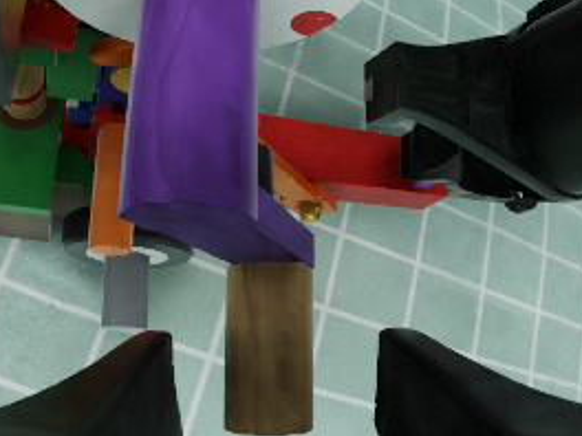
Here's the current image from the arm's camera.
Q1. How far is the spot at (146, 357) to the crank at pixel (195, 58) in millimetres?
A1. Approx. 43 mm.

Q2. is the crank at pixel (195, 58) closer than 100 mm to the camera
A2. Yes.

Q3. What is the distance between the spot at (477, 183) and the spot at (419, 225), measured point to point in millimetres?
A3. Approx. 119 mm.

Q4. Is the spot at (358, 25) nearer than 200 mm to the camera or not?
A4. No.

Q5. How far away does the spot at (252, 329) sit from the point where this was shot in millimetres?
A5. Approx. 98 mm.

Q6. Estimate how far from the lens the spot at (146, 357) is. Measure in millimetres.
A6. Approx. 80 mm.

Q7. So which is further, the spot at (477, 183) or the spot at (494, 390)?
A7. The spot at (477, 183).

